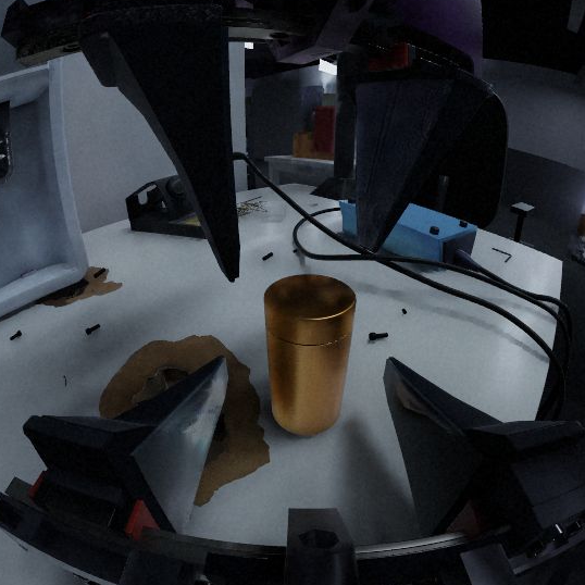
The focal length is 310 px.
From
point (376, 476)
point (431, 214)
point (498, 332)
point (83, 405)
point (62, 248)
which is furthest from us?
point (431, 214)

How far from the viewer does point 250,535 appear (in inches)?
3.36

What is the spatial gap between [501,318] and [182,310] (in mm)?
253

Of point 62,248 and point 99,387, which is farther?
point 62,248

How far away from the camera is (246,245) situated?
336 millimetres

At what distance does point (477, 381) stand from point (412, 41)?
0.575 ft

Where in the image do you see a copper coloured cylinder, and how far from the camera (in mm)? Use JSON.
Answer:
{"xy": [310, 370], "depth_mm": 106}

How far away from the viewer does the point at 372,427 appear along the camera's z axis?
5.09 inches

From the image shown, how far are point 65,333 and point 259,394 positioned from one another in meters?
0.168

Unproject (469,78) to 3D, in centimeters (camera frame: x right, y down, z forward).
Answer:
(5.5, -7.0, 7.0)

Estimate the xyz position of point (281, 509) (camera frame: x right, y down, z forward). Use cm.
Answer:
(-0.5, 8.2, 9.5)

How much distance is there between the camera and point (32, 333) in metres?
0.191

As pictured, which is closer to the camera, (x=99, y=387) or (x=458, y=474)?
(x=458, y=474)

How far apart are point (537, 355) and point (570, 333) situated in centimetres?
10.8

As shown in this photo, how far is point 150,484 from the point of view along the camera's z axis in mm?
60

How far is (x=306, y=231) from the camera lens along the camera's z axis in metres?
0.379

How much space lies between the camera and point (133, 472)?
2.17 inches

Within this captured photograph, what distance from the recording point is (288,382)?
111 millimetres
